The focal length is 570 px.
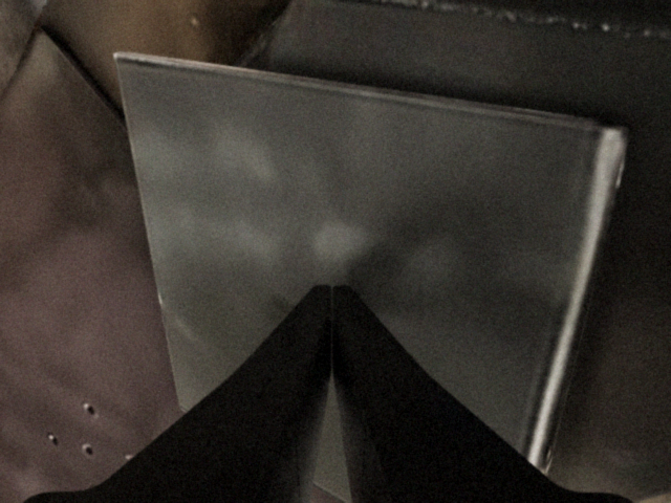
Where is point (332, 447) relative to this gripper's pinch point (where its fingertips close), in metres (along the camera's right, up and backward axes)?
(0.000, -0.046, -0.032)

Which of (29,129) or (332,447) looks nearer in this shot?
(332,447)

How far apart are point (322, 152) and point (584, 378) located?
7.1cm

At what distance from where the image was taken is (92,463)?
24.2 centimetres

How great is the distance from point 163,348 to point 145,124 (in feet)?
0.300

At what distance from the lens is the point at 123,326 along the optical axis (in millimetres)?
215

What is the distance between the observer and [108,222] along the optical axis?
205 millimetres

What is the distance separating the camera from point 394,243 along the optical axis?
0.399 ft

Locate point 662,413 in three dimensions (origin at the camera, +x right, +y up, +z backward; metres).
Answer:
(0.062, -0.031, -0.109)

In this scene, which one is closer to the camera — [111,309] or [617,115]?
[617,115]

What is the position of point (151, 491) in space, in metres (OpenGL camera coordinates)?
(-0.021, -0.027, -0.064)

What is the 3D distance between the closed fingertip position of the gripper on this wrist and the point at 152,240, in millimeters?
70

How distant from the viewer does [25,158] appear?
212 mm

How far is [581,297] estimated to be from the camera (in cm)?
10.3

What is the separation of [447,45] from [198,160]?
0.237 feet

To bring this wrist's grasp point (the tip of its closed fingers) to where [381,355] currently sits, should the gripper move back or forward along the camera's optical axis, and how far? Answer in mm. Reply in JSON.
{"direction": "back", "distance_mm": 37}

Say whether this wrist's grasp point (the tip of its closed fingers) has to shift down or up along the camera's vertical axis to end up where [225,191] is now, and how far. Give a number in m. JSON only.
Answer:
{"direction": "up", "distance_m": 0.026}

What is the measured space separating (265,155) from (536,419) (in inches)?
3.24

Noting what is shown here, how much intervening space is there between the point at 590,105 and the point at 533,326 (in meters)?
0.042

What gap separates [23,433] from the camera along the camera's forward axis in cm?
25.5

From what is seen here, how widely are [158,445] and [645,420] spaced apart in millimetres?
92

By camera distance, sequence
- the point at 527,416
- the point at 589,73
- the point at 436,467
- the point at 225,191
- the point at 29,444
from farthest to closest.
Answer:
1. the point at 29,444
2. the point at 225,191
3. the point at 527,416
4. the point at 589,73
5. the point at 436,467

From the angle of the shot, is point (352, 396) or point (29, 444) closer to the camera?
point (352, 396)

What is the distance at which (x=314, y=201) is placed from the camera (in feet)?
0.426

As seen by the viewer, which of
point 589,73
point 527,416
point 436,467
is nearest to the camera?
point 436,467

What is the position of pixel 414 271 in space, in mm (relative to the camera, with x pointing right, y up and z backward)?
(17, -4, -122)

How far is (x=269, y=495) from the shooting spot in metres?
0.066
